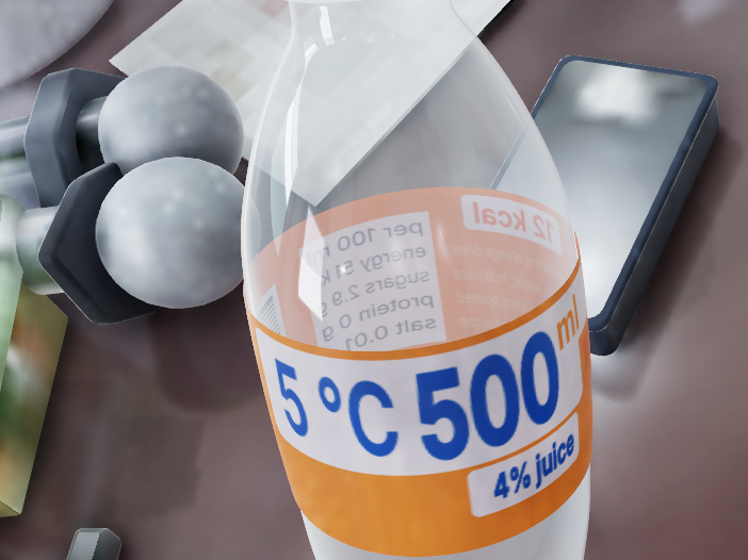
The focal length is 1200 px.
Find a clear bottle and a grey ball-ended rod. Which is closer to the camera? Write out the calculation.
Clear bottle: at (458, 440), depth ≈ 21.0 cm
Grey ball-ended rod: at (185, 221), depth ≈ 40.8 cm
Comparison: 21.0 < 40.8
Answer: clear bottle
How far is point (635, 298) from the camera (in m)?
0.398
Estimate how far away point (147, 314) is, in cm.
45.6
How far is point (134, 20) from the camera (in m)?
0.570
